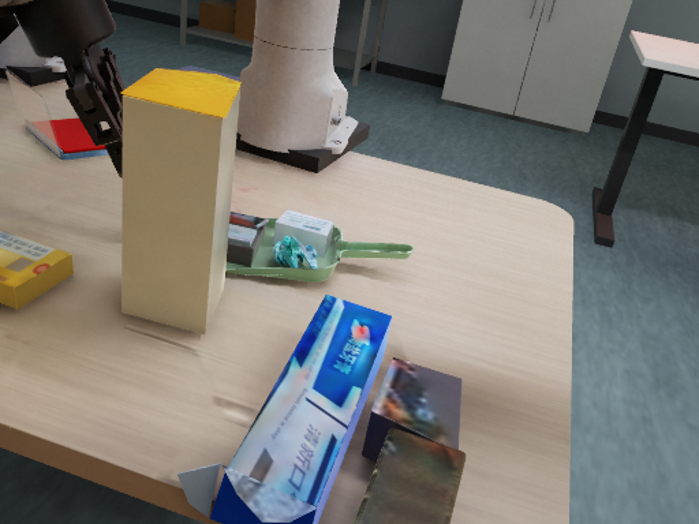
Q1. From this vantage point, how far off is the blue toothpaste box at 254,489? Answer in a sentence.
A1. The blue toothpaste box at 254,489 lies at roughly 0.404m from the camera.

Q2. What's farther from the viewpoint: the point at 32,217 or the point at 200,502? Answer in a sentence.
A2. Between the point at 200,502 and the point at 32,217, the one that lies farther from the camera is the point at 32,217.

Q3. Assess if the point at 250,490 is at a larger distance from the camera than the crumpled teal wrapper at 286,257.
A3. Nope

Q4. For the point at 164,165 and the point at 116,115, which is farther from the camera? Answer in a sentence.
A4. Out of the point at 164,165 and the point at 116,115, the one further from the camera is the point at 116,115.

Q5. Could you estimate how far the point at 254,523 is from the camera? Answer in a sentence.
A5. The camera is separated from the point at 254,523 by 0.424m.

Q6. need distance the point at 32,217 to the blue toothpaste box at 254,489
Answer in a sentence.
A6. Between the point at 32,217 and the blue toothpaste box at 254,489, the distance is 0.470m.

